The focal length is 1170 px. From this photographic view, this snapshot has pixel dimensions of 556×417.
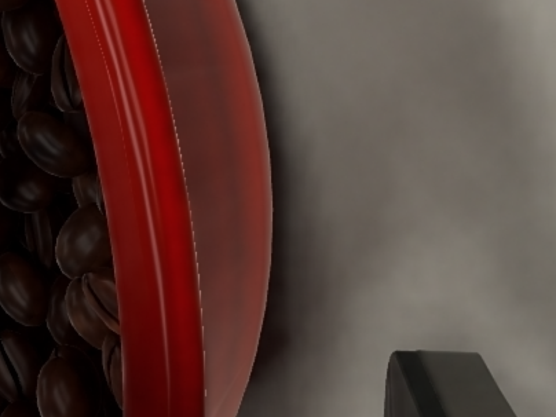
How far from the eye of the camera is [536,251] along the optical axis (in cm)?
12.9

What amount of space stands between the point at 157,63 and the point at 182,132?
0.063ft

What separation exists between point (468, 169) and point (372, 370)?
0.096 feet

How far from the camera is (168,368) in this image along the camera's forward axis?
0.085m

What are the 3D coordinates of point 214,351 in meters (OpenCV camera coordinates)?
(-0.006, 0.014, 0.111)

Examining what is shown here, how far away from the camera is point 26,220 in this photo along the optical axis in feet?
0.502

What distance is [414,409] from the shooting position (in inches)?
3.20

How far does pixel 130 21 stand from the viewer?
0.267ft

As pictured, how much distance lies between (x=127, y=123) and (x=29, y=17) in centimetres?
5.3

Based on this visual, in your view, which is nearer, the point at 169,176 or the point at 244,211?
the point at 169,176

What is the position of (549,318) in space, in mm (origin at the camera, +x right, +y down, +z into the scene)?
(30, 12, 130)

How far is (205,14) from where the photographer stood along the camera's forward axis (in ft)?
0.376

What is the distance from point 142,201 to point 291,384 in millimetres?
75

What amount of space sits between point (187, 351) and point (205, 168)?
0.026m

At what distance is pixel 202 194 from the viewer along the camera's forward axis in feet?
0.345

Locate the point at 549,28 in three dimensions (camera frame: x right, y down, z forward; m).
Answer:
(0.028, -0.019, 0.123)

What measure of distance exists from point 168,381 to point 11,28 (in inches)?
2.36

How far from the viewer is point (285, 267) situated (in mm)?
149

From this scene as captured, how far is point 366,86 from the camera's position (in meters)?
0.137
